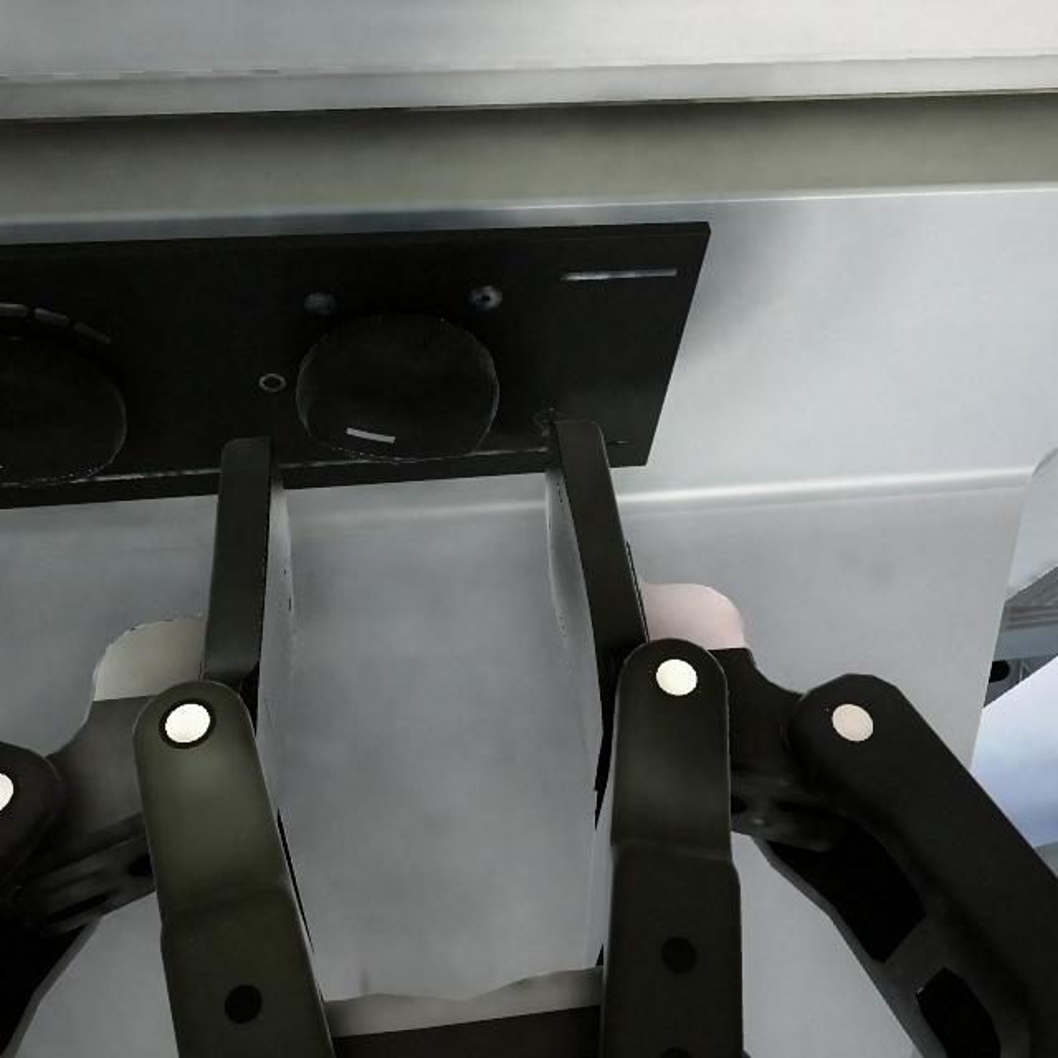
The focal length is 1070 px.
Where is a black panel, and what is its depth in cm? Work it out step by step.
Pixel: (432, 366)
Endpoints: (297, 388), (498, 388)
Size in pixels = 498 - 297 = 201 px
True size ≈ 2.7 cm
Depth = focal length * true size / size in pixels = 1070 * 2.7 / 201 = 14.4 cm
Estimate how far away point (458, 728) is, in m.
0.182
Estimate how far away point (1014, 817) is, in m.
0.571
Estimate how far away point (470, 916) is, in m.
0.180
